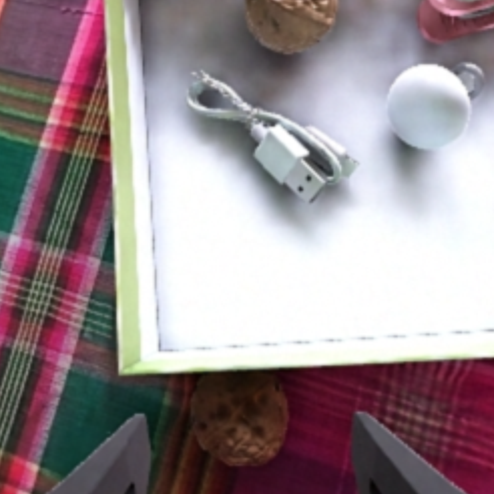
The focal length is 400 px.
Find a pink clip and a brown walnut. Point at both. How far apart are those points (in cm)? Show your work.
Pink clip: at (470, 9), depth ≈ 12.8 cm
Brown walnut: at (235, 406), depth ≈ 11.9 cm
Offset across the image ≈ 14.4 cm
Depth offset = 12.8 − 11.9 = 0.9 cm
Distance = √(offset across the image² + depth offset²) = √(14.4² + 0.9²) = 14.4 cm
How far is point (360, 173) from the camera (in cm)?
14.4
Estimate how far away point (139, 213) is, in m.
0.14
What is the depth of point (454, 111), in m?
0.12
